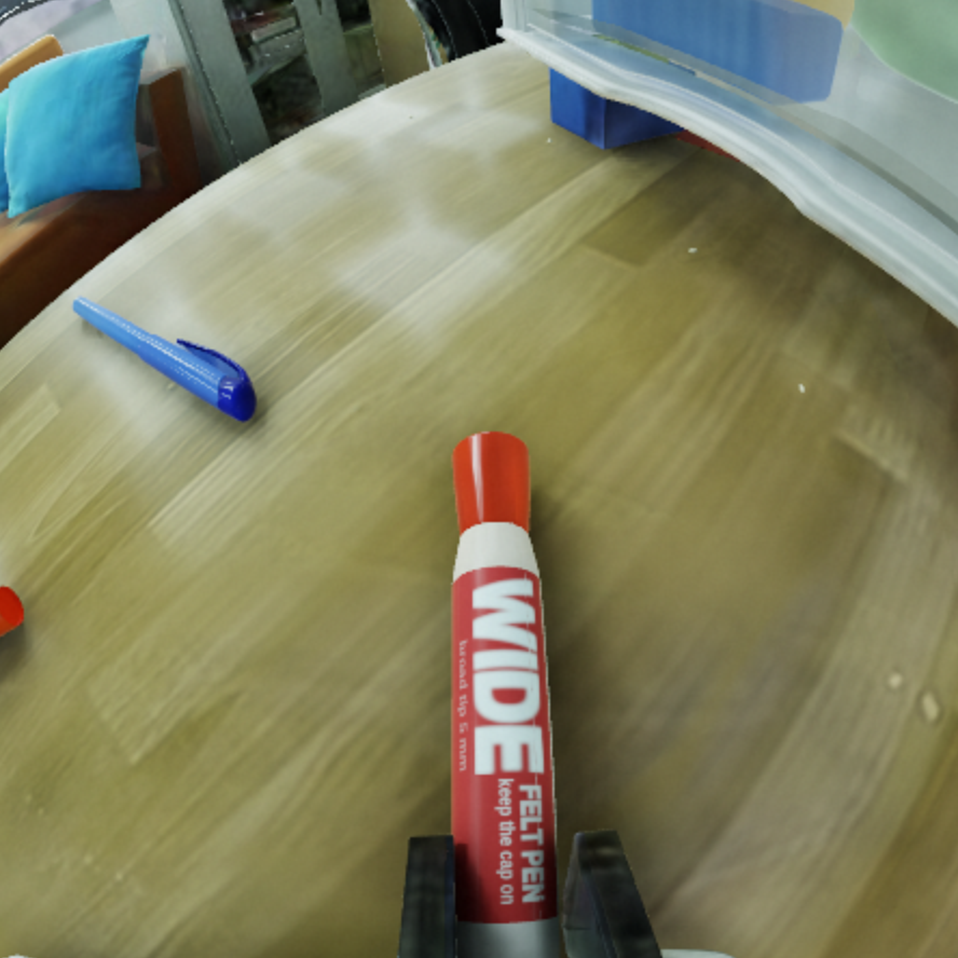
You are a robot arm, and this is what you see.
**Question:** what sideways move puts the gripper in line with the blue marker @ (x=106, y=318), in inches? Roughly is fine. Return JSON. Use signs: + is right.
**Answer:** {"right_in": -6}

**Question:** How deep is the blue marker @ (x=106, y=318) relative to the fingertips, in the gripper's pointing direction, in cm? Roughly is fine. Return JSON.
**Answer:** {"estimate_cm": 13}

